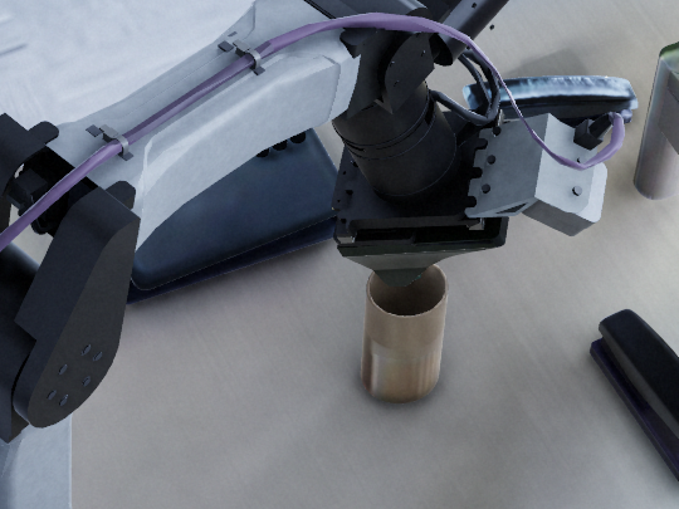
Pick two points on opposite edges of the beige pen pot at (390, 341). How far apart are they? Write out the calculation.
True size: about 5.2 cm
Edges: (363, 330), (443, 335)
Size in the image = sqrt((443 - 363)^2 + (335 - 330)^2) = 80 px
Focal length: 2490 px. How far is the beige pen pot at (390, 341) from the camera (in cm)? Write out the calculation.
Depth = focal length * true size / size in the image = 2490 * 5.2 / 80 = 161.8 cm
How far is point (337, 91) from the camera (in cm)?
127.8
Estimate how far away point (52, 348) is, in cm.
116.8
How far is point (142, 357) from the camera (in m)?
1.655
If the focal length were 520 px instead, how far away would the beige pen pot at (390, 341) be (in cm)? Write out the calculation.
Depth = focal length * true size / size in the image = 520 * 5.2 / 80 = 33.8 cm
